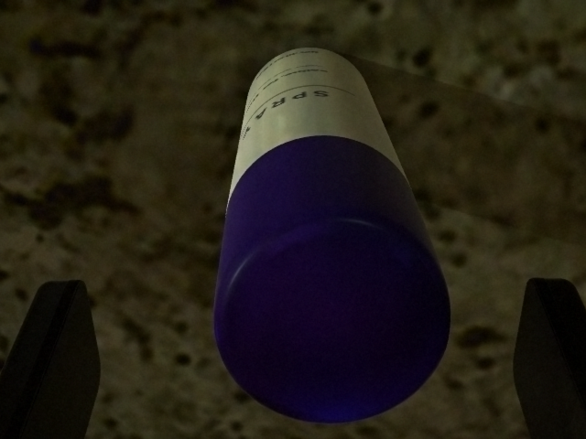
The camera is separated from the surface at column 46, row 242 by 23.7 centimetres.
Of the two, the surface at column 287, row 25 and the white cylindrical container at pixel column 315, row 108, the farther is the surface at column 287, row 25.
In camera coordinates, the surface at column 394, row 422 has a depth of 26.3 centimetres.
